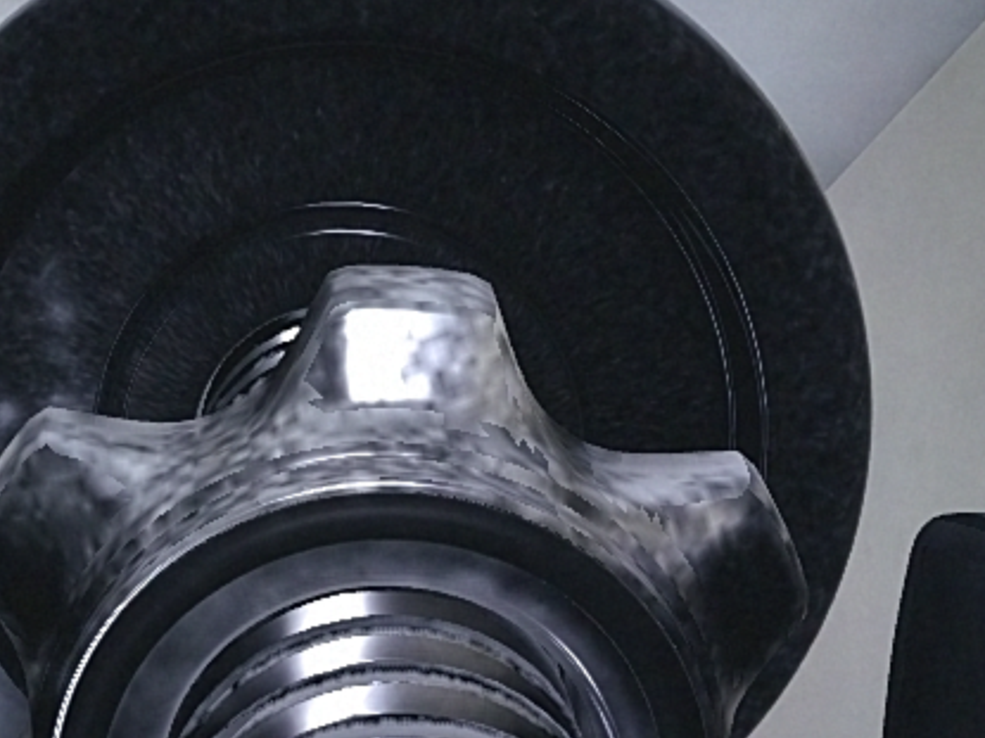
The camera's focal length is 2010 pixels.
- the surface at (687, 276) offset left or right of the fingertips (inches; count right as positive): +1.1
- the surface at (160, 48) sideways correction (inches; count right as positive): -0.6
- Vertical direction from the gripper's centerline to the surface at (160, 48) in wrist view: up
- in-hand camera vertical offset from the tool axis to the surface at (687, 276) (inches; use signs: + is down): -0.6
